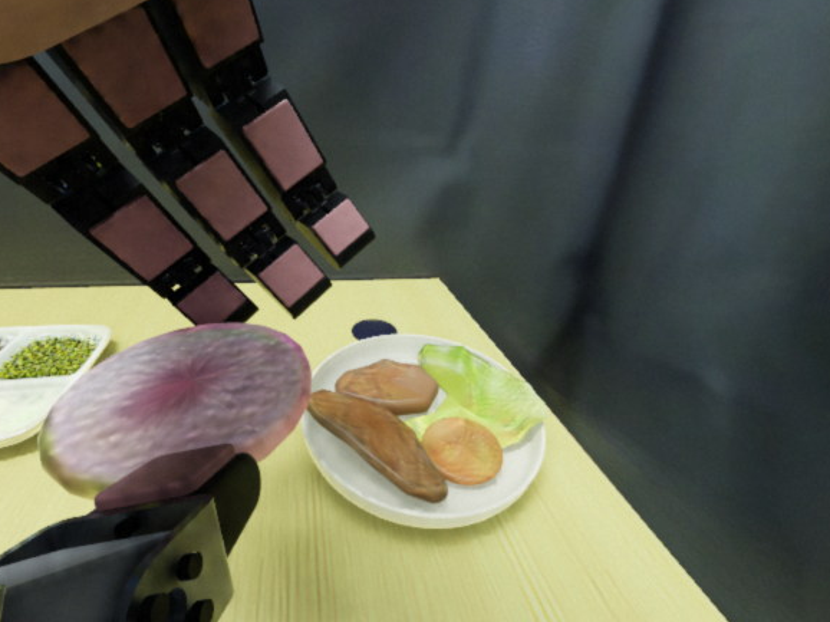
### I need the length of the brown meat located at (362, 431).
Approximately 5.1 in.

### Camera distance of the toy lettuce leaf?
About 14.2 in.

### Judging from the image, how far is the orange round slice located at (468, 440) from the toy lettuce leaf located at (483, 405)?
2.1 in or so.

